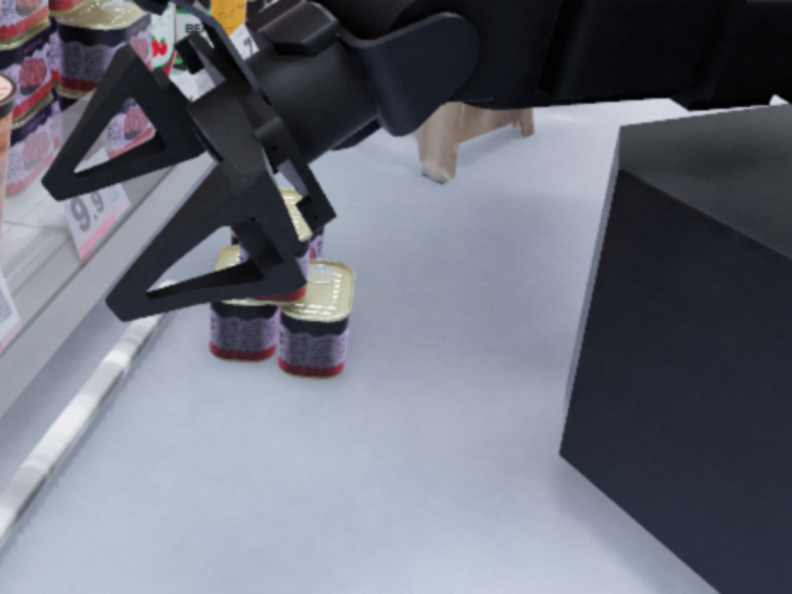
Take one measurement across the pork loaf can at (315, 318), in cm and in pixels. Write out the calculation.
Actual size: about 5.4 cm
Edges: (279, 314), (348, 323)
Apparent size = sqrt((348 - 279)^2 + (323 - 314)^2) = 70 px
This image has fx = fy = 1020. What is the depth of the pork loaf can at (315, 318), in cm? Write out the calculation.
Depth = focal length * actual size / apparent size = 1020 * 5.4 / 70 = 78.7 cm
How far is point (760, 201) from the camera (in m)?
0.58
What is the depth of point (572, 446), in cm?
67.6
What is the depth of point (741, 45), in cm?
56.5
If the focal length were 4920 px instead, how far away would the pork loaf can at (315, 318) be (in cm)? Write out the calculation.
Depth = focal length * actual size / apparent size = 4920 * 5.4 / 70 = 379.5 cm
